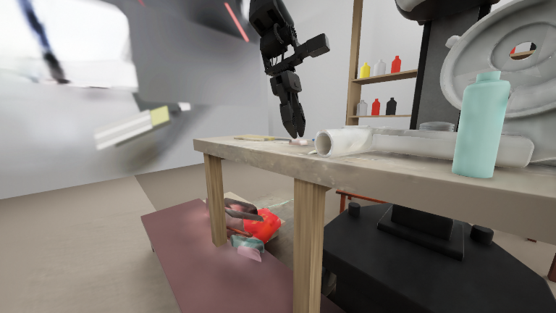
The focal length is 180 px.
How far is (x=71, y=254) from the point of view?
101.2cm

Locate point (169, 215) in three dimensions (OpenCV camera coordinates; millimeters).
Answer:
(-633, 343, 1034)

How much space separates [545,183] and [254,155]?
0.431 metres

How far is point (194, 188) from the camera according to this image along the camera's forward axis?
6.423 feet

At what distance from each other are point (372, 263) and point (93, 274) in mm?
1275

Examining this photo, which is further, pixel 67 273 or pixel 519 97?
pixel 67 273

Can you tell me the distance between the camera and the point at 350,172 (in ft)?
0.927

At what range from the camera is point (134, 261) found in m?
0.955

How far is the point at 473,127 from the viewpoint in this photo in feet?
0.690

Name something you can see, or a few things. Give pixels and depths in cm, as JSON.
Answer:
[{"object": "yellow rounded slab", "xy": [250, 138], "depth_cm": 60.9}]

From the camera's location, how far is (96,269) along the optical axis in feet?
2.974

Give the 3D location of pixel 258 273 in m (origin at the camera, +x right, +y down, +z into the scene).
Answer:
(-0.072, 0.420, 0.639)

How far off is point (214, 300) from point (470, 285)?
0.725 meters

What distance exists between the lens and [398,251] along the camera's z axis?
2.005 ft

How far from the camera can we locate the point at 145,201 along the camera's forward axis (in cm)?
167.9

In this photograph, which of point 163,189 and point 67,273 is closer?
point 67,273

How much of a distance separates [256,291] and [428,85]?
2.907 feet

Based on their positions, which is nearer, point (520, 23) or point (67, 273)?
point (520, 23)
